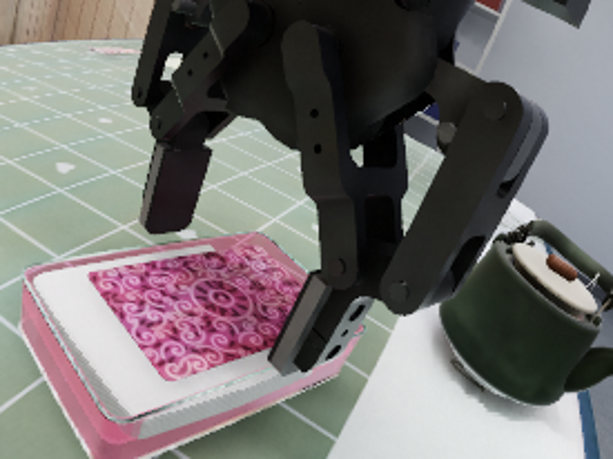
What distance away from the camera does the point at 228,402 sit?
6.02 inches

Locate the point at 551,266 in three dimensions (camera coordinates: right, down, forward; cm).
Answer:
(13.7, 1.4, 25.6)

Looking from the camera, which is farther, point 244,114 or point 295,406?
point 295,406

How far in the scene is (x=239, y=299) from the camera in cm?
19.1

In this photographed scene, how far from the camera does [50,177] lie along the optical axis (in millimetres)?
277

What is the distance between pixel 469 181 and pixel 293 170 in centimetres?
33.9

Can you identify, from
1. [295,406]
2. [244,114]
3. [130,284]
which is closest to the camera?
[244,114]

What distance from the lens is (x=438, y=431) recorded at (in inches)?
8.52

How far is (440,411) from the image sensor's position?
0.230 meters

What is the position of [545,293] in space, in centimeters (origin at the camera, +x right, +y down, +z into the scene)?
(12.7, 2.7, 24.5)

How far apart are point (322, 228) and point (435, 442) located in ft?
0.442

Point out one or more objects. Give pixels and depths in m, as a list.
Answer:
- dark green kettle (491, 301): 0.250 m
- pink patterned packet (206, 288): 0.188 m

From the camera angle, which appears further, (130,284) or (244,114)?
(130,284)

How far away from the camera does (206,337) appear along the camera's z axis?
16.4cm

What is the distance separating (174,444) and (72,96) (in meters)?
0.375

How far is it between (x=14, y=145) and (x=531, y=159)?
312 millimetres

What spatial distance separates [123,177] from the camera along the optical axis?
0.310 m

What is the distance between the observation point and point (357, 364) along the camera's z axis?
235mm
